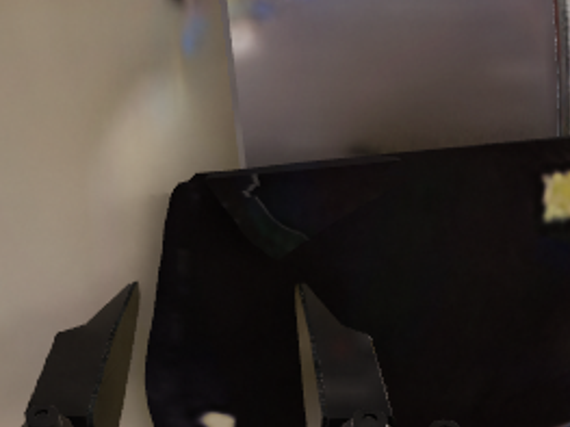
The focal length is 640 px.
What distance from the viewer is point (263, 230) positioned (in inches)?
6.69

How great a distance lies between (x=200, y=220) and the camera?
0.573 ft

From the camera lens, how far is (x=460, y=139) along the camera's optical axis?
0.206 meters

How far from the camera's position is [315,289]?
0.177 m

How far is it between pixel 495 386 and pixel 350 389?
0.110 m

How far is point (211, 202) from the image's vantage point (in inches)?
6.89

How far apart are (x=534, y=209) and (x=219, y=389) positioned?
0.112m

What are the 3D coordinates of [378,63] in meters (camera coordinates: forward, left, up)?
(0.189, -0.029, 0.045)

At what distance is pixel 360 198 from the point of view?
7.01 inches

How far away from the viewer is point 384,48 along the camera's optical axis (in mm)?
189

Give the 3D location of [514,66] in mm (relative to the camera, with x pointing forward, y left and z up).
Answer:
(209, -81, 50)

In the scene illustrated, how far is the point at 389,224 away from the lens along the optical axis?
18.1 centimetres

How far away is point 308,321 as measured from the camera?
0.470 feet

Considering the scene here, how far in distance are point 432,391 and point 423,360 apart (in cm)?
1.5

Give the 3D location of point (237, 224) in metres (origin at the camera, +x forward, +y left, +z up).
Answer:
(0.167, 0.012, -0.003)
